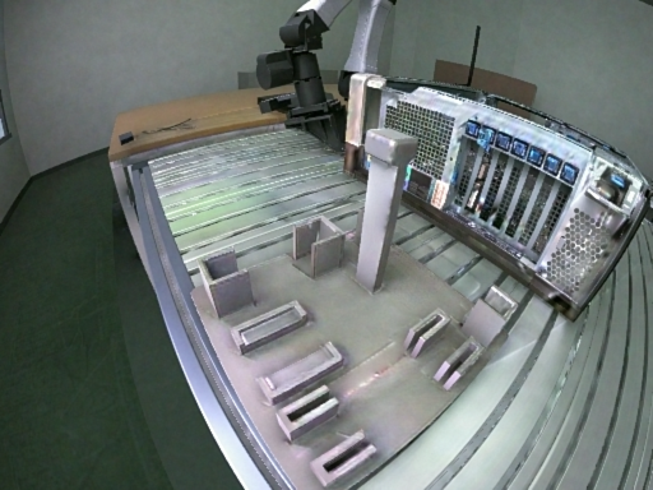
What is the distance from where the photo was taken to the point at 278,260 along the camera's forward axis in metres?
0.288

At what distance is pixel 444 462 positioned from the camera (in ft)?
0.469

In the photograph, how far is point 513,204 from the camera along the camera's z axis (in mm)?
293

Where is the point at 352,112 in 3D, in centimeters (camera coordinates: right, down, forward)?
(4.0, -20.4, 41.4)

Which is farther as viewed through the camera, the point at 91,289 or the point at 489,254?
the point at 91,289

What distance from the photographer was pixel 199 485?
0.641m

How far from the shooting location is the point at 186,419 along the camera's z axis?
0.828 meters

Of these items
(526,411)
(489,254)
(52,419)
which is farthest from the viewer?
(52,419)

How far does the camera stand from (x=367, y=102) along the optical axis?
0.426 meters

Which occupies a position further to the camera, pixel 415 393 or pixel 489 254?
pixel 489 254

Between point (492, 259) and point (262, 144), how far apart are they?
51.3 centimetres

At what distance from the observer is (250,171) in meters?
0.484

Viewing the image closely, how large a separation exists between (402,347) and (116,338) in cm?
136.8

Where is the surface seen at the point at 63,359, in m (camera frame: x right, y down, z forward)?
(-1.240, 0.537, 0.880)

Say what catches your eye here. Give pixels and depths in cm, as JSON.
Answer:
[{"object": "parts holder tray", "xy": [338, 327], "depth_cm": 22.7}, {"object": "open computer case", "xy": [602, 174], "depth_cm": 17.9}]

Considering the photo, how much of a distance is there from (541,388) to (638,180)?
211 millimetres

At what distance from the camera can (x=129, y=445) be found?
68.7 cm

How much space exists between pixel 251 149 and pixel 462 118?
1.410 feet
